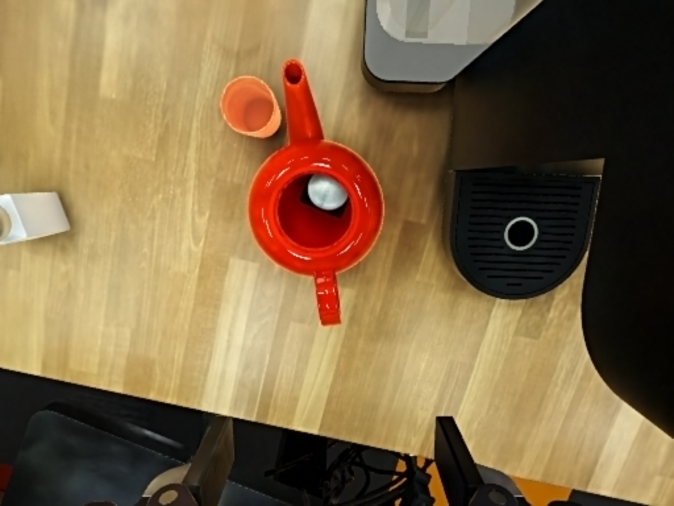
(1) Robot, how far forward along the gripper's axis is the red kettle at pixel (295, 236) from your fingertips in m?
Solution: To be level with the red kettle at pixel (295, 236), the gripper must still advance 0.178 m.
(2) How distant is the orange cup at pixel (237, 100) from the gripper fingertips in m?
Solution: Measured at the fingertips, my distance to the orange cup at pixel (237, 100) is 0.245 m.
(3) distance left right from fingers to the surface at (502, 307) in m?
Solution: Compared with the fingertips, the surface at (502, 307) sits off to the side by 0.161 m right.
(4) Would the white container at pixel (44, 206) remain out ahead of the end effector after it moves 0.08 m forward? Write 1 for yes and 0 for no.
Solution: 1
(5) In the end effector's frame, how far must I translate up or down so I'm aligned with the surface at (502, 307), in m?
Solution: The up/down offset of the surface at (502, 307) from the tool axis, in the gripper frame, is 0.012 m down.
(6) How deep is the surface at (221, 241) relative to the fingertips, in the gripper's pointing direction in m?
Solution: In the gripper's forward direction, the gap from the tips to the surface at (221, 241) measures 0.183 m.
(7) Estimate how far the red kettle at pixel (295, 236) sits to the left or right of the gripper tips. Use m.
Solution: The left/right gap between the gripper fingers and the red kettle at pixel (295, 236) measures 0.036 m left.
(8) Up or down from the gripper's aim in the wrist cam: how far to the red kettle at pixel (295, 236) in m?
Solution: Aligning the fingers with the red kettle at pixel (295, 236), as seen in the wrist camera, takes a vertical move of 0.058 m up.
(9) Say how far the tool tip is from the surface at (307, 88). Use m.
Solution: The gap from the gripper tips to the surface at (307, 88) is around 0.193 m.
